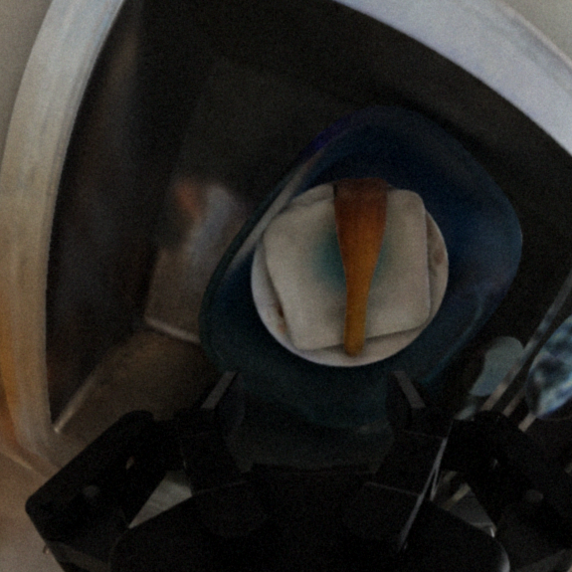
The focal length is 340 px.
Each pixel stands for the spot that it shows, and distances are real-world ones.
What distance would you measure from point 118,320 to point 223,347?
13.5cm

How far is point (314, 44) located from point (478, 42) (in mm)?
114

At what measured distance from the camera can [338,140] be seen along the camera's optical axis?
10.34 inches

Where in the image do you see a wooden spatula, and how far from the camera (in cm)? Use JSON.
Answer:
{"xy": [368, 226], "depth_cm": 30.7}

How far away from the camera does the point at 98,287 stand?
0.901 ft

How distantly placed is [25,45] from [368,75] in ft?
0.78

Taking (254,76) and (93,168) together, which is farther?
(254,76)

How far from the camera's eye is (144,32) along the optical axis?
0.528 ft

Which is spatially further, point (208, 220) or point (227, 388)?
point (208, 220)

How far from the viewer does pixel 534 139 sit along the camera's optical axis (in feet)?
0.53

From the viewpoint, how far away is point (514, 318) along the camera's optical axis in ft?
1.35

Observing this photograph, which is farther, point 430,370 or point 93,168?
point 430,370

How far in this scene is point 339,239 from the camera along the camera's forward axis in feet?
1.03

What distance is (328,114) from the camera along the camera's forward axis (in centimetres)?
32.4

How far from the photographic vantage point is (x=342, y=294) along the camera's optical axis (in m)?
0.38

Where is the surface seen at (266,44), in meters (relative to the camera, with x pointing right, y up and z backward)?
(-0.021, 0.200, -0.234)

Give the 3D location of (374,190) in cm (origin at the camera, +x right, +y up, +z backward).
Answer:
(7.9, 8.6, -29.2)

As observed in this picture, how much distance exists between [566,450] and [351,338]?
348mm
